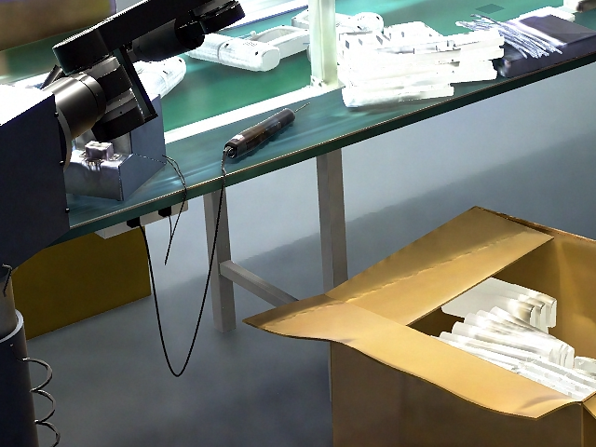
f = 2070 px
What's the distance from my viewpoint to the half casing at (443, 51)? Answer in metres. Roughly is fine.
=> 4.1
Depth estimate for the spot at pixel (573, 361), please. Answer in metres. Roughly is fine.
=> 4.1
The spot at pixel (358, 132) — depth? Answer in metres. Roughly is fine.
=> 4.0
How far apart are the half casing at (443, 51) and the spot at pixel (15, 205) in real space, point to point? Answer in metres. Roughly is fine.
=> 1.3
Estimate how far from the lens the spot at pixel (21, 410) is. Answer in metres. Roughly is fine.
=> 3.2
